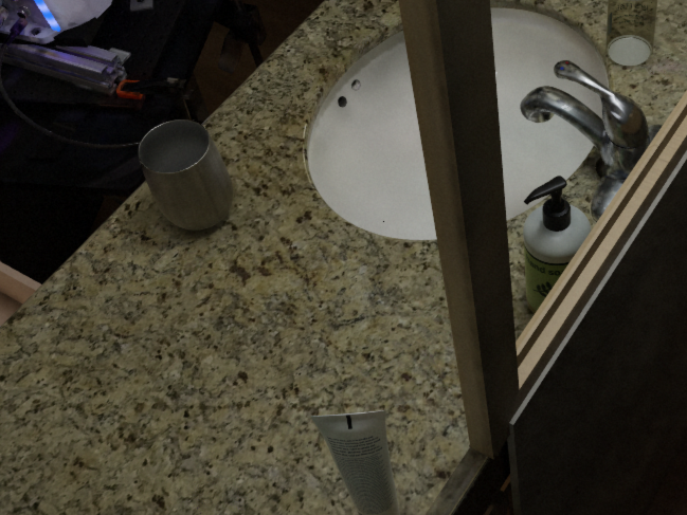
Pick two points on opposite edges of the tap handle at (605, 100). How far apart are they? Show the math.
Actual size ≈ 11.6 cm
Edges: (573, 62), (642, 143)
Size in pixels = sqrt((642 - 573)^2 + (143 - 62)^2) = 106 px
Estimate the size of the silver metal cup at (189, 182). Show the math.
Actual size ≈ 12.4 cm
Edges: (160, 123), (211, 226)
Size in pixels = sqrt((211 - 160)^2 + (226 - 123)^2) = 115 px
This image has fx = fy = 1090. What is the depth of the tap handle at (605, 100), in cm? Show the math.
Depth = focal length * actual size / size in pixels = 1090 * 11.6 / 106 = 119.3 cm
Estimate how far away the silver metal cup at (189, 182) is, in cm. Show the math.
Depth = focal length * actual size / size in pixels = 1090 * 12.4 / 115 = 117.5 cm
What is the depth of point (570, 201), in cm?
122.6
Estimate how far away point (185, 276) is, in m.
1.198
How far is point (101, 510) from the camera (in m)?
1.037
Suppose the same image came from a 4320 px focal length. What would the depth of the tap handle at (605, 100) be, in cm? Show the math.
Depth = focal length * actual size / size in pixels = 4320 * 11.6 / 106 = 472.8 cm
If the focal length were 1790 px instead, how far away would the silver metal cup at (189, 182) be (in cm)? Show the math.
Depth = focal length * actual size / size in pixels = 1790 * 12.4 / 115 = 193.0 cm
